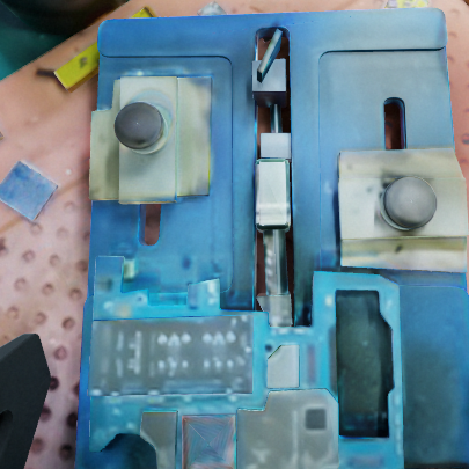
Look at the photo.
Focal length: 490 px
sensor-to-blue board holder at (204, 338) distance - 10.4 cm
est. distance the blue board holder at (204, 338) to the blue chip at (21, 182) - 6.5 cm
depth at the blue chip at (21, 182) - 12.6 cm
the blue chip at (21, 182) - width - 1.3 cm
